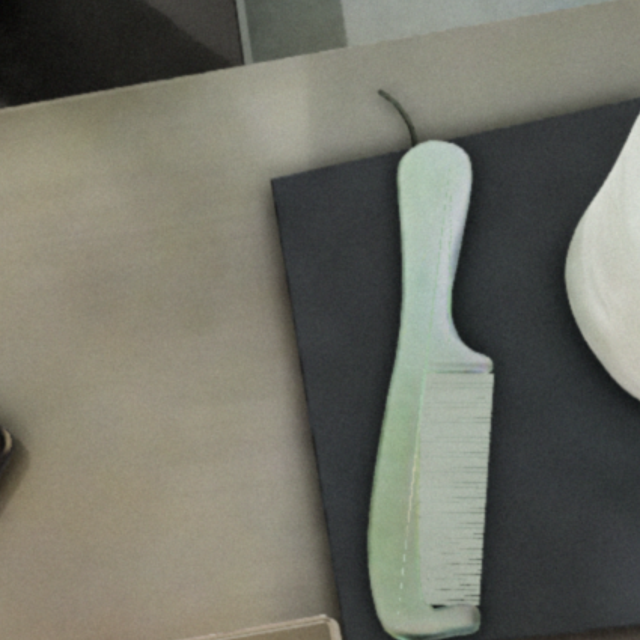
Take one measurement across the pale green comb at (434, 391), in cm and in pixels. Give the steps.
True size ≈ 4.1 cm
Endpoints: (388, 389), (492, 395)
Size in pixels = √((492 - 388)² + (395 - 389)²) = 104 px
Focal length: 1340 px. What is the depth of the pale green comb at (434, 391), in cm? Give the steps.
Depth = focal length × true size / size in pixels = 1340 × 4.1 / 104 = 52.8 cm
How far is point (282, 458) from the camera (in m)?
0.556
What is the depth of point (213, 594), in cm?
55.0
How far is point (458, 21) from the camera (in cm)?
160.7
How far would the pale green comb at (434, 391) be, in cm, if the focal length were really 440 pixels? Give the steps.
Depth = focal length × true size / size in pixels = 440 × 4.1 / 104 = 17.3 cm
